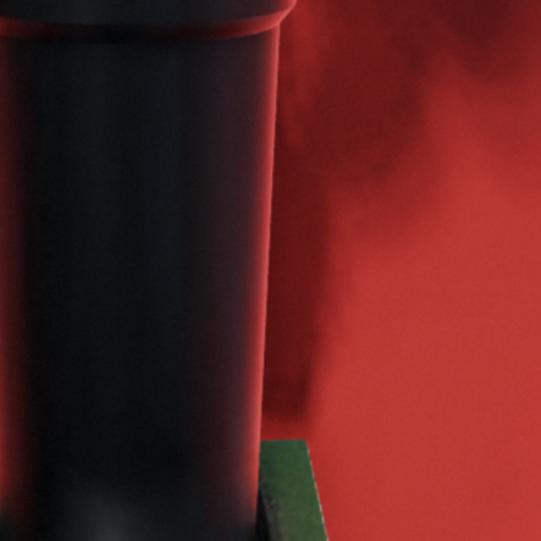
Query: Can you tell if the point at (66, 308) is more than 4.7 cm away from the camera? Answer yes or no.
Result: Yes
Query: Which of these is closer to the viewer: the black hand pump seen at (130, 501) or the point at (264, 474)?
Result: The black hand pump seen at (130, 501) is closer to the camera.
Query: What's the camera depth reading for the point at (260, 139)?
Result: I'd estimate 11 cm.
